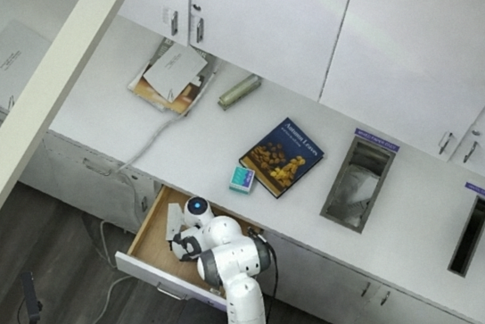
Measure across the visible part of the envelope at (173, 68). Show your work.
True span ~ 14.6 cm
Edge pixels: (161, 56), (188, 83)
Apparent span = sqrt((188 - 161)**2 + (83 - 56)**2) = 38 px
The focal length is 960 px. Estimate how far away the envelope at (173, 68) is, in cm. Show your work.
Depth = focal length * true span / apparent span = 960 * 14.6 / 38 = 368.8 cm
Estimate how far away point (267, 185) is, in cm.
337.3
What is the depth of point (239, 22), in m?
2.791
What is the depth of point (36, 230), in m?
4.151
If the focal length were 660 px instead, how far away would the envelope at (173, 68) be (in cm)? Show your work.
Depth = focal length * true span / apparent span = 660 * 14.6 / 38 = 253.6 cm
